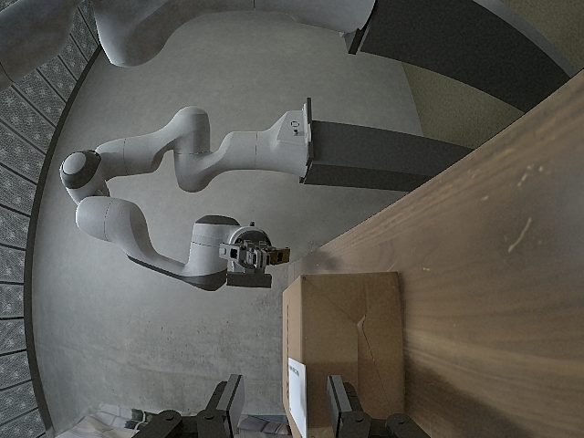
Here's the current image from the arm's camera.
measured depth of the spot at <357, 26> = 9.9 inches
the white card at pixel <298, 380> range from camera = 5.9 inches
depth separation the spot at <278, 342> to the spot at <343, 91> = 14.6 inches
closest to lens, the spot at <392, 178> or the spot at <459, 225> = the spot at <459, 225>
